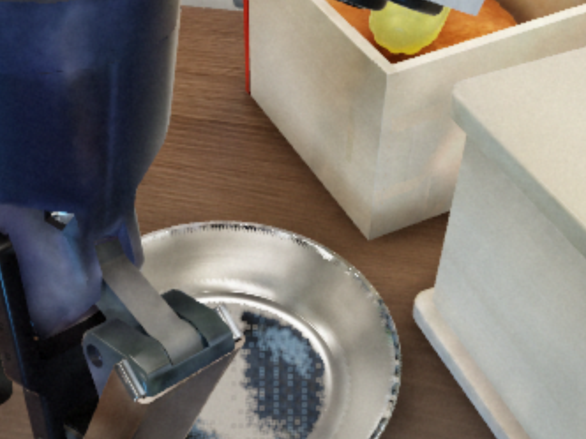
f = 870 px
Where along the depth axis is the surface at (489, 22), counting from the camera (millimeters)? I'd say 408 millimetres.
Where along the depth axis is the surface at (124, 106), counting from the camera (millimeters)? I'd say 179 millimetres.
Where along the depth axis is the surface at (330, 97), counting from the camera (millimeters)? I'd say 384 millimetres.
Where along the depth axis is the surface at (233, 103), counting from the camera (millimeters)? I'd say 470 millimetres.
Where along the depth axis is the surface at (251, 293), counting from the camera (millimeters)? I'd say 371 millimetres.
